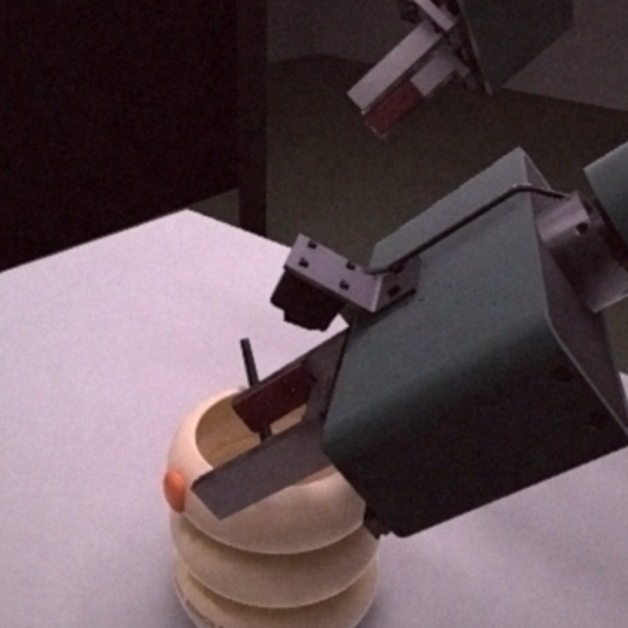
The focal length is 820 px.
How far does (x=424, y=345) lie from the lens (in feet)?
0.78

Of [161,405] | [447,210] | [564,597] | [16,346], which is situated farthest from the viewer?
[16,346]

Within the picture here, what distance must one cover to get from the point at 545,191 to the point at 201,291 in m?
0.47

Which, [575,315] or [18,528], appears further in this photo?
[18,528]

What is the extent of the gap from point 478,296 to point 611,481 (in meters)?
0.32

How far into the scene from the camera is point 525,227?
10.13 inches

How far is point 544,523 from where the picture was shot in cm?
48.0

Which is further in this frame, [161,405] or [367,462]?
[161,405]

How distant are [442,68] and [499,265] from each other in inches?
13.81

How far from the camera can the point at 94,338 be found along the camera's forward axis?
2.113ft

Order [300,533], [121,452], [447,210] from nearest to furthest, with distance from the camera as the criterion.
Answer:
1. [447,210]
2. [300,533]
3. [121,452]

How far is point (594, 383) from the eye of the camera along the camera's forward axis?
0.695ft

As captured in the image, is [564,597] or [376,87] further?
[376,87]

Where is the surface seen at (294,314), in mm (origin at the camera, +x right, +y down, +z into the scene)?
(-7, 0, 288)

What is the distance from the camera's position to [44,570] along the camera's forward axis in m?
0.43

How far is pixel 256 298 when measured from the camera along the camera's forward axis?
711 mm

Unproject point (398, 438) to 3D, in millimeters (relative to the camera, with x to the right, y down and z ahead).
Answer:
(23, 34, 226)

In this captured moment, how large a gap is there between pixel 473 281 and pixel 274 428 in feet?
0.70

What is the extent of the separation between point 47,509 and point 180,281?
300 mm

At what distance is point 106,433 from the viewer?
53.8cm

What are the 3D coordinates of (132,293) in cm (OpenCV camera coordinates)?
(-15.9, -1.8, 71.3)

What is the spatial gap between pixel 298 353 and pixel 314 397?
361mm

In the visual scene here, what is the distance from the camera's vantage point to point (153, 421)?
55.2cm
